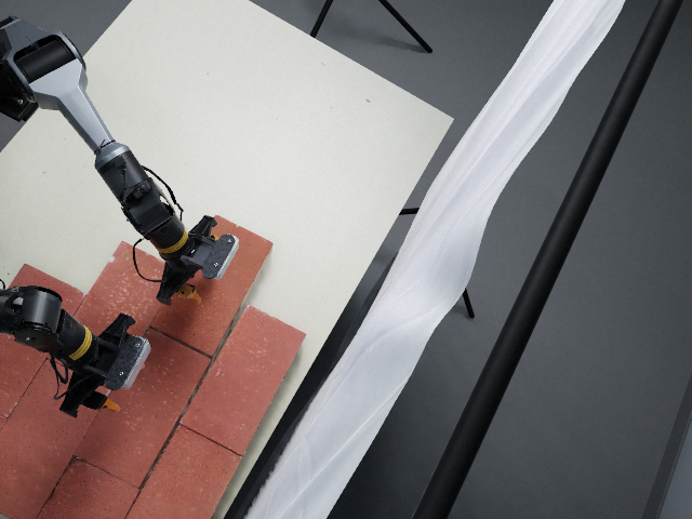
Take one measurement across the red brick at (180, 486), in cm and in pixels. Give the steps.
True size: about 11.8 cm
Opposite edges: (152, 471), (217, 505)
Size in the image = sqrt((217 - 152)^2 + (505 - 471)^2) = 73 px
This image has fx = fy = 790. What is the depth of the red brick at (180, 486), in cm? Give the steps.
Depth = focal length * true size / size in the image = 790 * 11.8 / 73 = 127.7 cm
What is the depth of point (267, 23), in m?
1.674
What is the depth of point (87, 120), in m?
1.138
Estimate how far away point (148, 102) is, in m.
1.558
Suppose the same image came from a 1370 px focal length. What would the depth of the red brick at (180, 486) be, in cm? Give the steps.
Depth = focal length * true size / size in the image = 1370 * 11.8 / 73 = 221.5 cm
